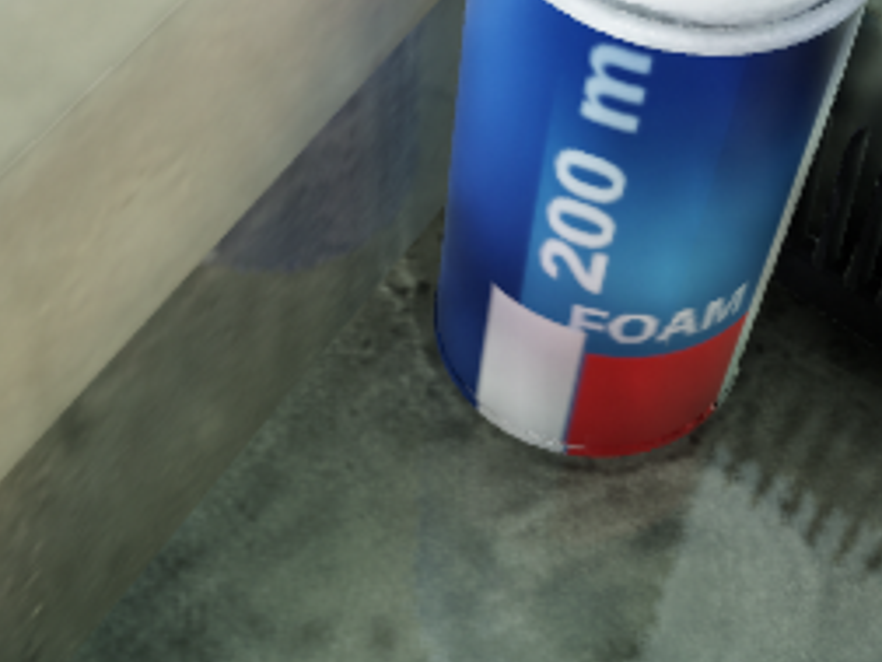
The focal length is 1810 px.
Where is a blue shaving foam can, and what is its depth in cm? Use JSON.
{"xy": [715, 36], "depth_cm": 25.6}
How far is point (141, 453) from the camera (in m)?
0.296
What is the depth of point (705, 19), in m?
0.259
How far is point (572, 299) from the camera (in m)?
0.312
